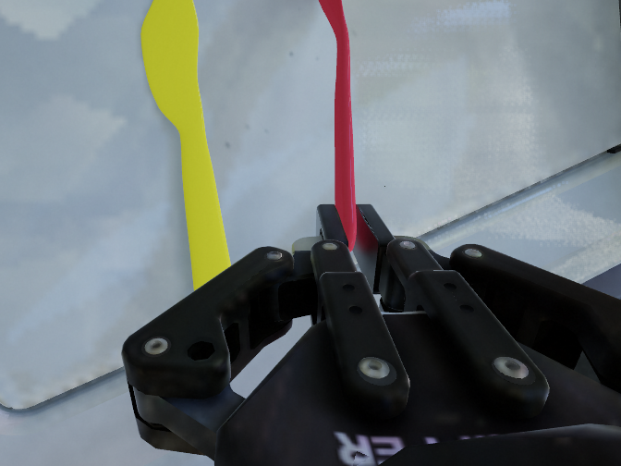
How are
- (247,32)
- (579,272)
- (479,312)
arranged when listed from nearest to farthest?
1. (479,312)
2. (247,32)
3. (579,272)

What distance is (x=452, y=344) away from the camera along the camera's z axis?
87mm

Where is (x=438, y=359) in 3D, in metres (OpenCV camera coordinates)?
(0.027, 0.027, 0.088)

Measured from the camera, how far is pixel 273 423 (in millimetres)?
70

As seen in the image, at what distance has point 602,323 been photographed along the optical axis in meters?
0.098

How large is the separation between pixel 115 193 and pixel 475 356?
16.7cm

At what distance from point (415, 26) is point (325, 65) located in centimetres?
5.7

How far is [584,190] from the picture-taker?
30.1cm

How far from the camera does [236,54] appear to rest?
18.9 cm

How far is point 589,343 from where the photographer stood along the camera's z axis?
0.100 meters

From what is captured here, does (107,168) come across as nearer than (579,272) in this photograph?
Yes

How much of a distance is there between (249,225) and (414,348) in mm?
136

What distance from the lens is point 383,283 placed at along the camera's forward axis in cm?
13.8

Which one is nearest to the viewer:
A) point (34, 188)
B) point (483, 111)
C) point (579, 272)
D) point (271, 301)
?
point (271, 301)

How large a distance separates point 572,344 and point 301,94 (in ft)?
0.509

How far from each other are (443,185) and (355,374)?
20.2 centimetres

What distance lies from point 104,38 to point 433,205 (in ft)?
0.657

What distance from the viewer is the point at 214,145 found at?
0.638ft

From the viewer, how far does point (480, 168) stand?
262 millimetres

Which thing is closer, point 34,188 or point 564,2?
point 34,188

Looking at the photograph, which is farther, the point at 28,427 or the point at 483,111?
the point at 483,111

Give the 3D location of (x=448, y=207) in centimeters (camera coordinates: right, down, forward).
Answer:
(8.5, -1.6, 26.0)

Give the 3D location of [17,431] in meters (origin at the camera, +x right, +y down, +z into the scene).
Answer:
(-0.151, 0.102, 0.187)
